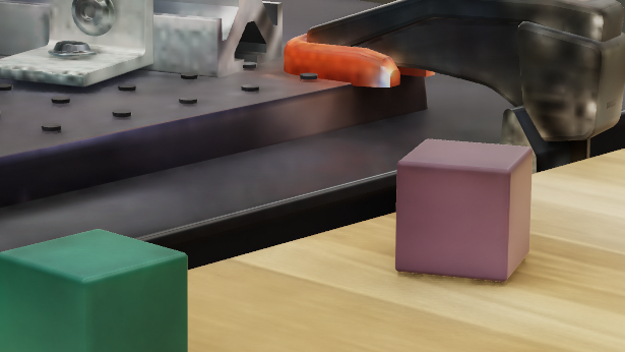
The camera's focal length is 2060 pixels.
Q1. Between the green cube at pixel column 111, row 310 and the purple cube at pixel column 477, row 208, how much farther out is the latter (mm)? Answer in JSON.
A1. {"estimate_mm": 83}

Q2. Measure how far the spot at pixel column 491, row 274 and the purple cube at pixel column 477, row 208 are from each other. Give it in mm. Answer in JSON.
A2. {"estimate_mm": 15}

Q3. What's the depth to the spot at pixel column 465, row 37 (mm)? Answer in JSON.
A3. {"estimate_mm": 594}

